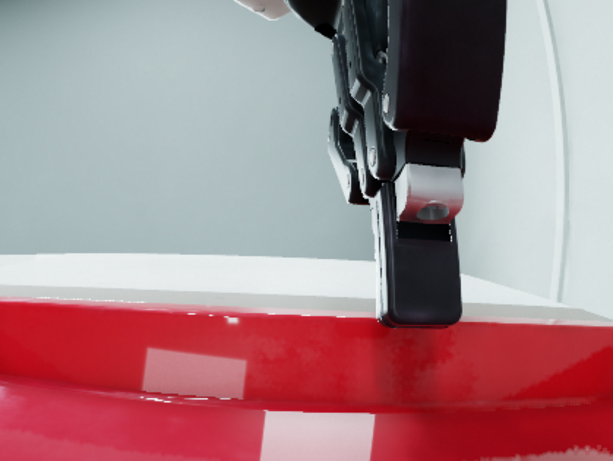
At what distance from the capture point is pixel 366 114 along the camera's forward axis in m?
0.117

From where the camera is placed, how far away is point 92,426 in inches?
3.89

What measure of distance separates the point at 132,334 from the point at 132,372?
1.4cm

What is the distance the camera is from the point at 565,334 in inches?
5.74

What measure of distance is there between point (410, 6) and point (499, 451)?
119mm

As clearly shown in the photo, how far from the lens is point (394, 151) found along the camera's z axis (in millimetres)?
107

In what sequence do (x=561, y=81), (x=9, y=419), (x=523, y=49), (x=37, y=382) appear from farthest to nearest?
(x=523, y=49)
(x=561, y=81)
(x=37, y=382)
(x=9, y=419)

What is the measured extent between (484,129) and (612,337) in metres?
0.128

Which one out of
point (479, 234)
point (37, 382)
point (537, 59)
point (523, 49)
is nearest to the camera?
point (37, 382)

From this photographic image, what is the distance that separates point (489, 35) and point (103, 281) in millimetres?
436

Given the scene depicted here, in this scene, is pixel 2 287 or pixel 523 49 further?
pixel 523 49

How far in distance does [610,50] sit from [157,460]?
4.453 feet

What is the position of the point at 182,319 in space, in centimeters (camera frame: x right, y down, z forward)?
(-4.2, 3.0, 13.4)

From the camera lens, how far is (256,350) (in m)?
0.133

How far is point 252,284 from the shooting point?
1.455 feet

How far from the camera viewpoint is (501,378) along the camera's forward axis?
0.453ft

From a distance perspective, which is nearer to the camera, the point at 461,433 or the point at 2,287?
the point at 461,433

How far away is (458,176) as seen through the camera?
0.332ft

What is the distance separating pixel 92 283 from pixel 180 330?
0.327 m

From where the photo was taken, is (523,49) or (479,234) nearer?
(523,49)

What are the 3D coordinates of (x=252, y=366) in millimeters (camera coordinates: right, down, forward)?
(-18, 45, 131)

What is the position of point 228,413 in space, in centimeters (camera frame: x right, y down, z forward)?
(-2.4, 5.8, 12.0)

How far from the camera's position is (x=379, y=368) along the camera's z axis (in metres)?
0.135
